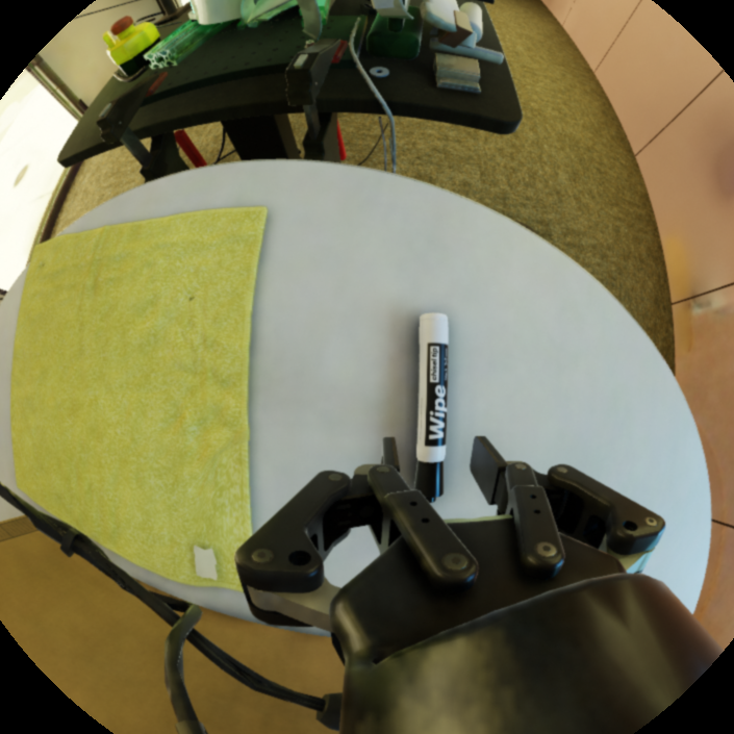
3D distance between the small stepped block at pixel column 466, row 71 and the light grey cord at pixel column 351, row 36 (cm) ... 12.2
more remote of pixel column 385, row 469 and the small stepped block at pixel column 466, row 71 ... small stepped block at pixel column 466, row 71
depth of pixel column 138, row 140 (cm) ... 22.6
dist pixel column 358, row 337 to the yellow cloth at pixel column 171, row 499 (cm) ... 19.1
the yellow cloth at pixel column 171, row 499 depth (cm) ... 19.6
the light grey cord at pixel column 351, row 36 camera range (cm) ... 18.7
